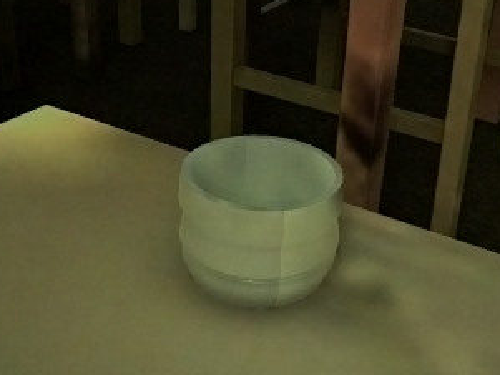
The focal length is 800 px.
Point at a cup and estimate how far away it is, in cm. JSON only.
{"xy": [288, 186], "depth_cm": 34.4}
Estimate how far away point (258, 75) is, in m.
1.195
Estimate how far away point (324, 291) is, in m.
0.325
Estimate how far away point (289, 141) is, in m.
0.334
